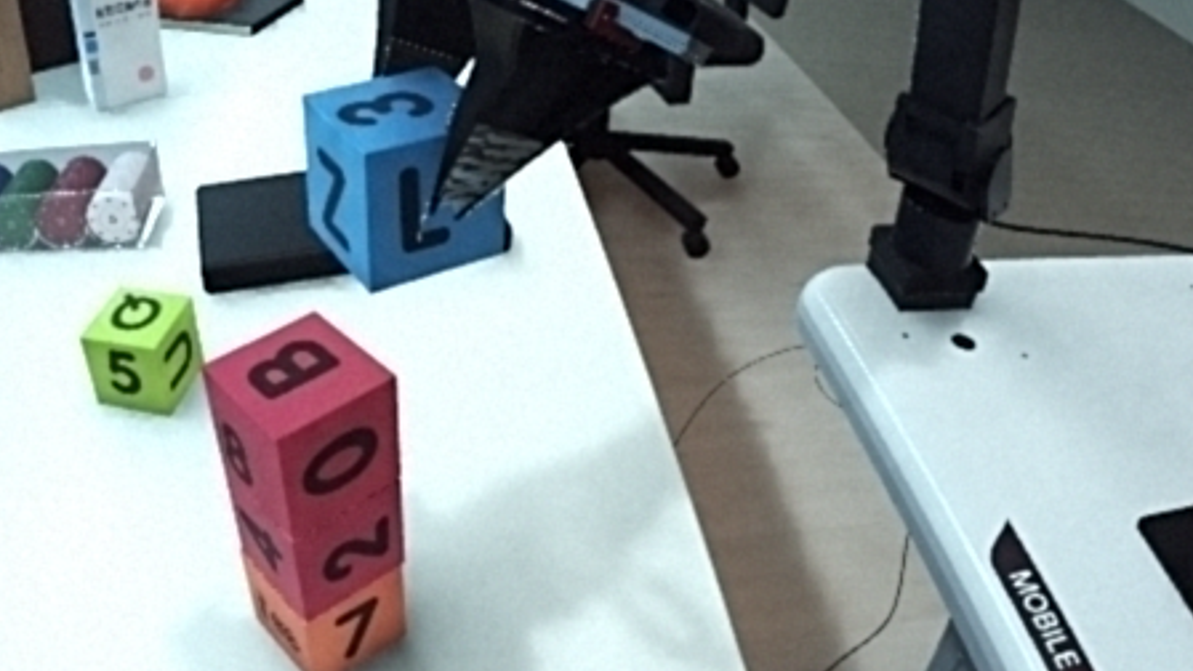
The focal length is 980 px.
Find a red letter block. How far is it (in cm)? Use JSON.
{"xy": [315, 432], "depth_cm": 31.7}
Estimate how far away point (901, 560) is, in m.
1.389
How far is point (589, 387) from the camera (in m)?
0.559
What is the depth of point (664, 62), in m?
1.742
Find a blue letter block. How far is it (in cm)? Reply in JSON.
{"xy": [403, 123], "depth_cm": 29.0}
